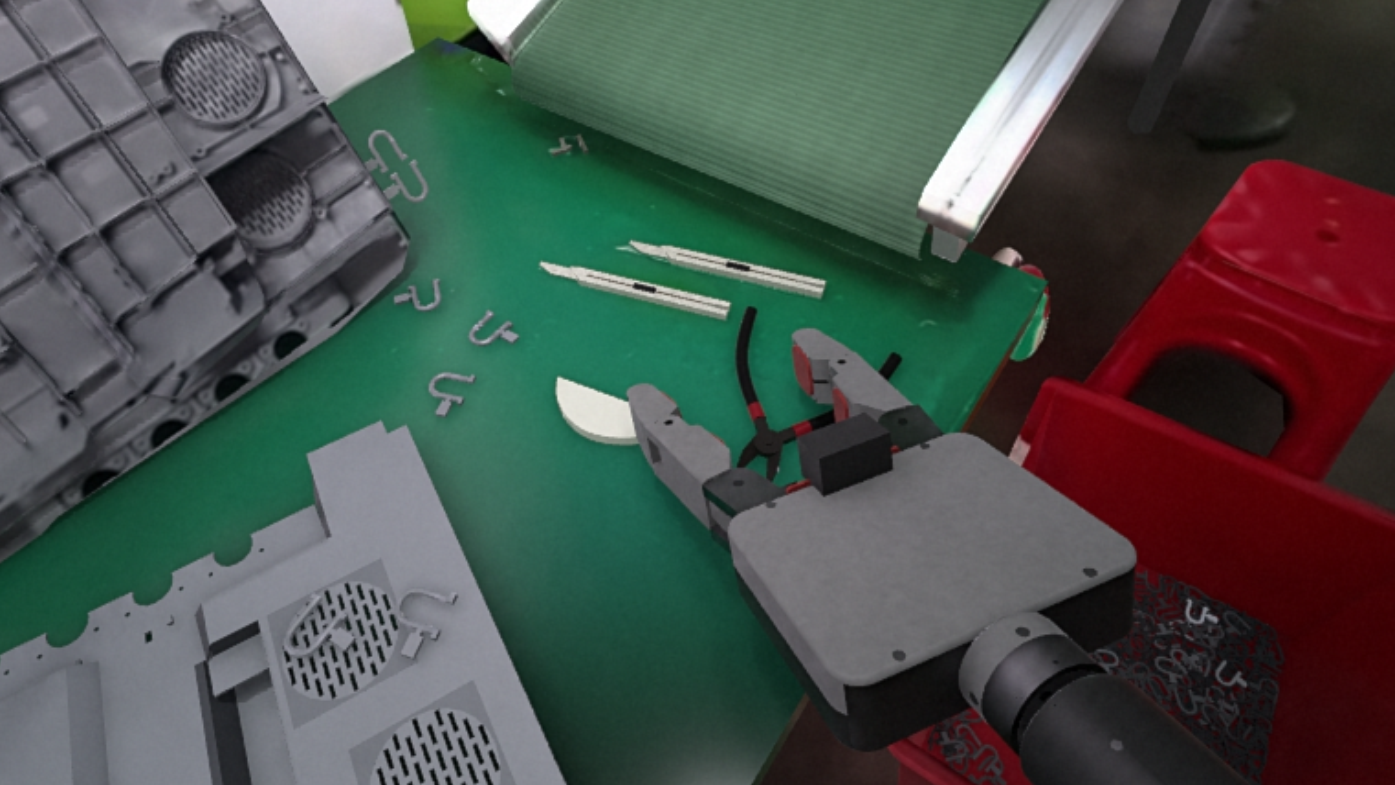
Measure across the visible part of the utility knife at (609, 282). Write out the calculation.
True size ≈ 16.6 cm
Edges: (542, 266), (728, 311)
Size in the image = √((728 − 542)² + (311 − 266)²) = 191 px
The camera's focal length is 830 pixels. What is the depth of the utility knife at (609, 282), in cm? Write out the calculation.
Distance from the camera = focal length × true size ÷ size in the image = 830 × 16.6 ÷ 191 = 72.1 cm
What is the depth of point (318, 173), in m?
0.668
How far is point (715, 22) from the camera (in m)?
0.752
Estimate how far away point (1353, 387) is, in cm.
102.0
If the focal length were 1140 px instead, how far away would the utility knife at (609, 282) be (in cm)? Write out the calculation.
Distance from the camera = focal length × true size ÷ size in the image = 1140 × 16.6 ÷ 191 = 99.1 cm
